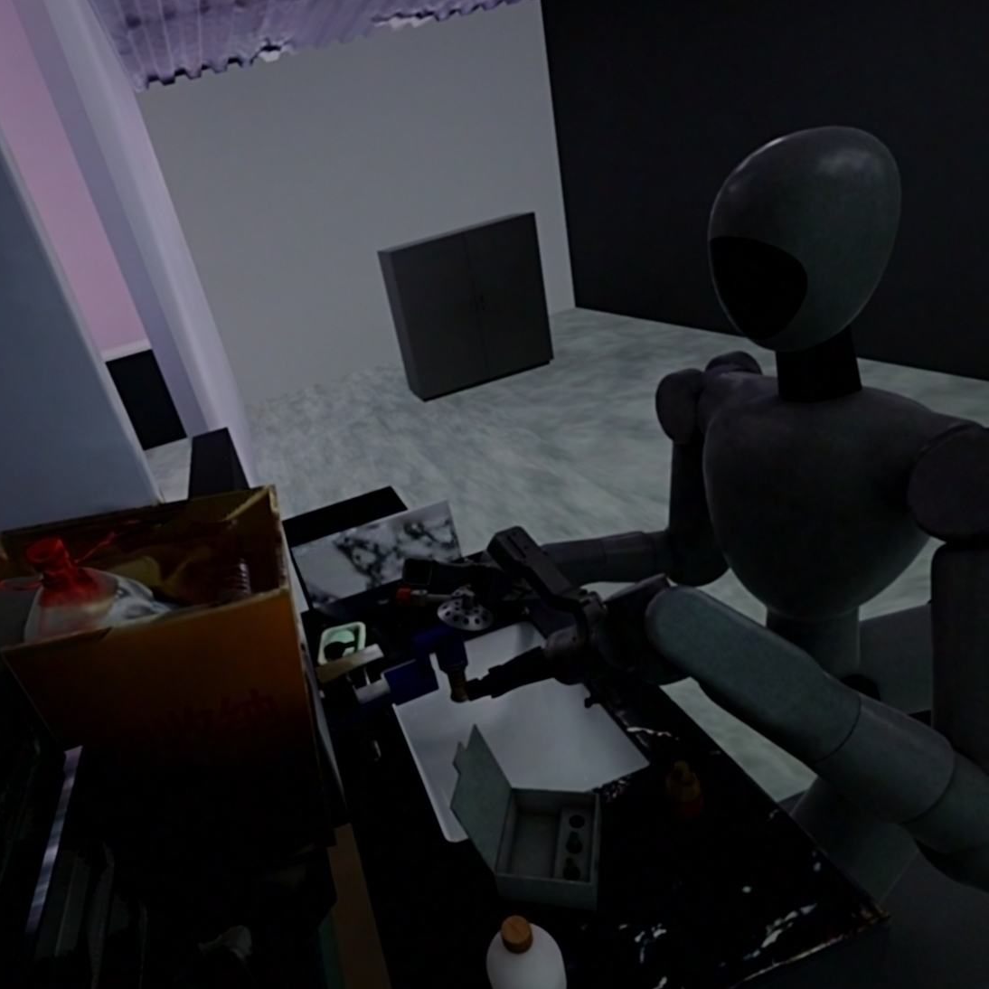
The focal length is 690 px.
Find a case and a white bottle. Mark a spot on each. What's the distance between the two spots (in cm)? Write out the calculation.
Case: pixel (519, 846), depth ≈ 85.9 cm
White bottle: pixel (533, 978), depth ≈ 65.6 cm
Difference across the image ≈ 4.6 cm
Depth difference = 85.9 − 65.6 = 20.3 cm
Straight-line distance = √(difference across the image² + depth difference²) = √(4.6² + 20.3²) = 20.8 cm
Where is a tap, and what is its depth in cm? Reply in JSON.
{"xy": [343, 701], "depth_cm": 99.2}
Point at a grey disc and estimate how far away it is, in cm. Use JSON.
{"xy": [479, 616], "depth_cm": 89.8}
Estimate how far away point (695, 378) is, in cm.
97.8
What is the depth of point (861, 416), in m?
0.732
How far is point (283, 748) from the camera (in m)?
1.113
